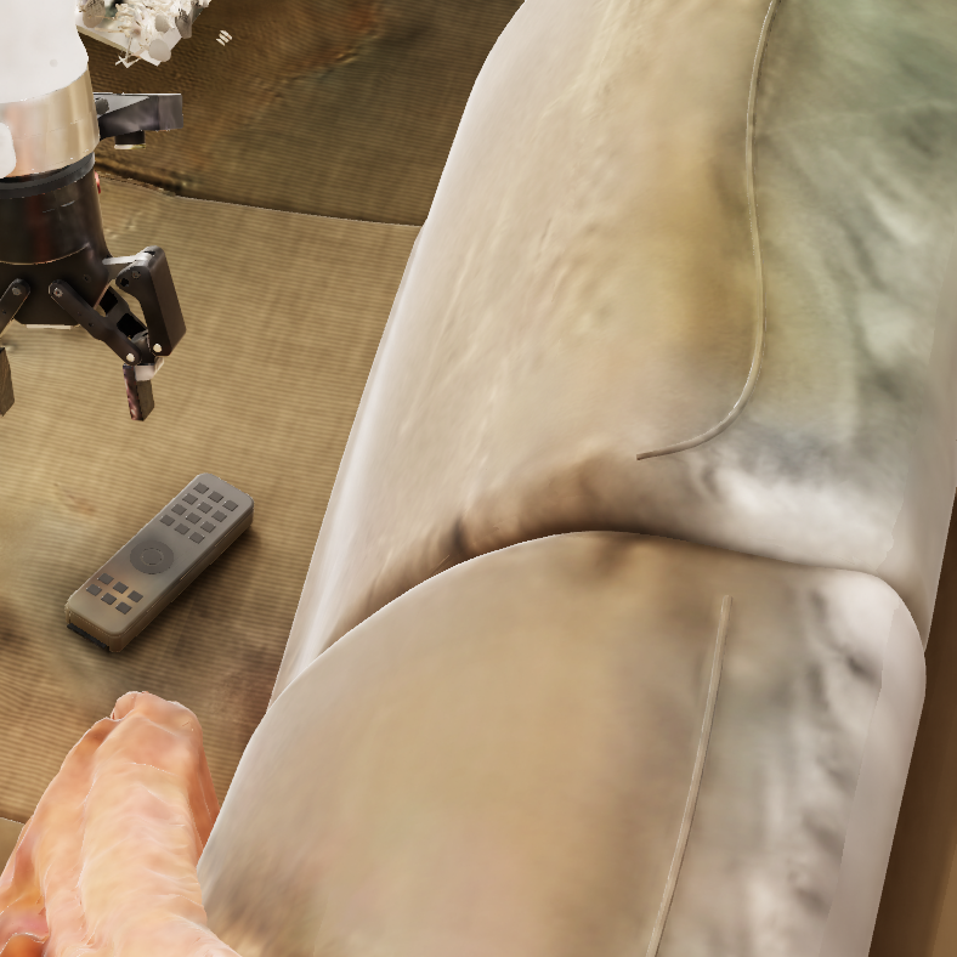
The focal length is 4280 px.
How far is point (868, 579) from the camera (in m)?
2.04
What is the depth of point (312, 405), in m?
2.65
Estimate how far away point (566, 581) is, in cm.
206.0
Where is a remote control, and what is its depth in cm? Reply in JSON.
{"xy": [128, 578], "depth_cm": 251.7}
